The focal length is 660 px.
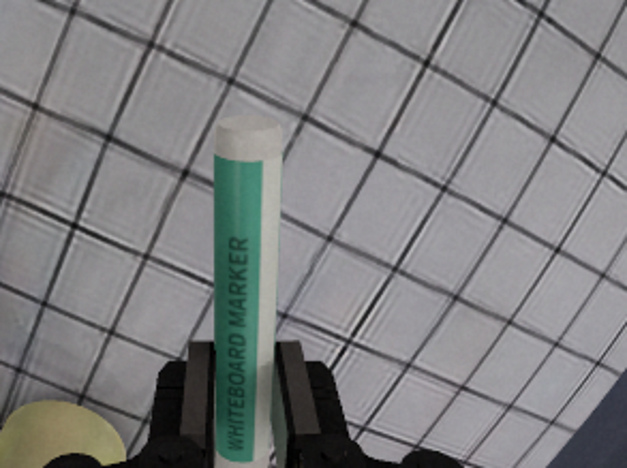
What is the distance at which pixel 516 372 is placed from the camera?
0.364m

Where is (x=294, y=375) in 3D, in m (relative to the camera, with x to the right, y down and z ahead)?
(-0.004, 0.032, 0.145)

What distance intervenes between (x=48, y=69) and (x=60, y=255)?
9.2 centimetres

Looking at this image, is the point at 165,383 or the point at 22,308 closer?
the point at 165,383

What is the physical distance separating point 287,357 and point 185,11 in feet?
0.574

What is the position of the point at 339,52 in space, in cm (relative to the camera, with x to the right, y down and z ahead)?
(1.2, -7.9, 28.0)

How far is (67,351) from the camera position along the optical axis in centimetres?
32.4

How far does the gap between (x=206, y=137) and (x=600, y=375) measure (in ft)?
0.900

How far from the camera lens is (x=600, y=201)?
12.85 inches

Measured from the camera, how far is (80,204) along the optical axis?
0.293 meters

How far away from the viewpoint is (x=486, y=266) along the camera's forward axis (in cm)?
33.2

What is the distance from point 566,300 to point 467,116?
0.124 metres

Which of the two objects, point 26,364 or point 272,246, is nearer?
point 272,246

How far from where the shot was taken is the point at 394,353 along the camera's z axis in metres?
0.347

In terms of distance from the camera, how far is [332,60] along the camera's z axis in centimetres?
28.1

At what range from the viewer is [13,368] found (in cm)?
32.4

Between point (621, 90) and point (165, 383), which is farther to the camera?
point (621, 90)
